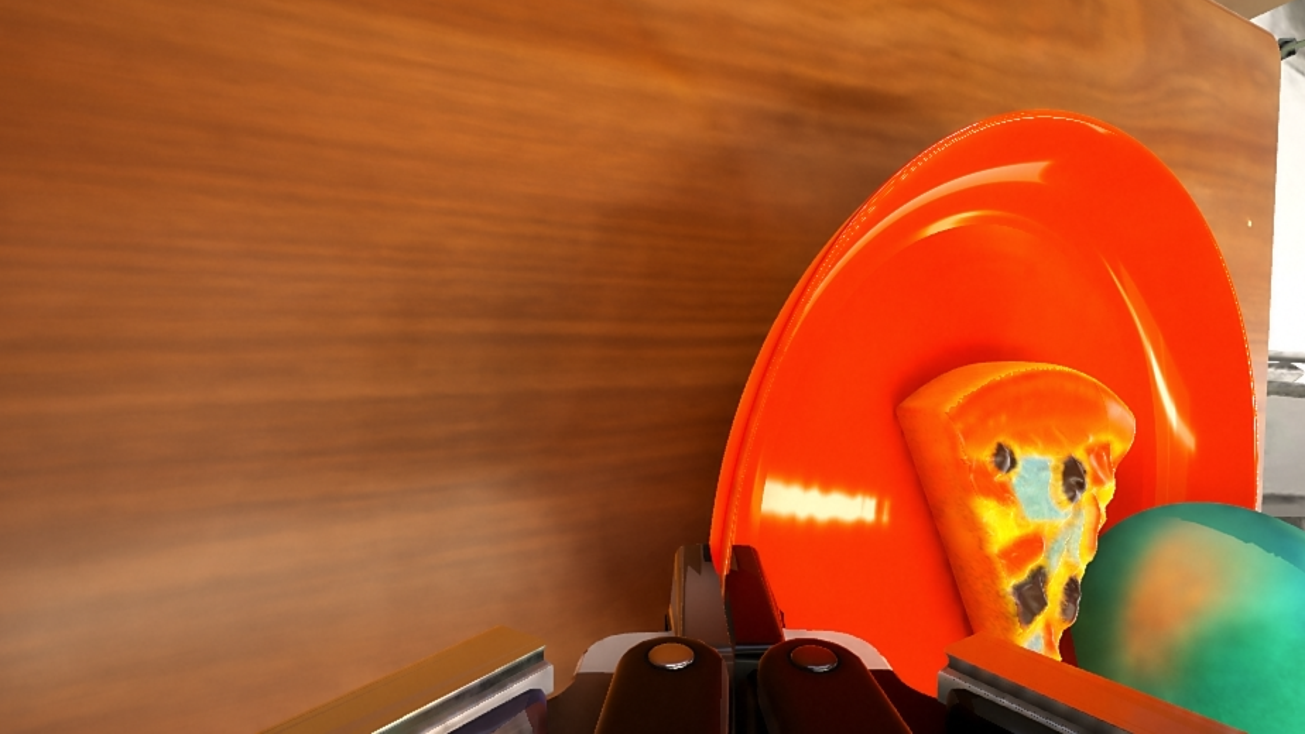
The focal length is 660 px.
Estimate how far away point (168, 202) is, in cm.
11.4
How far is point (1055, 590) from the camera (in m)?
0.14
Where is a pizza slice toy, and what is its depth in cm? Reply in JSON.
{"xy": [973, 448], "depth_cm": 13.1}
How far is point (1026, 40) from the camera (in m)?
0.23
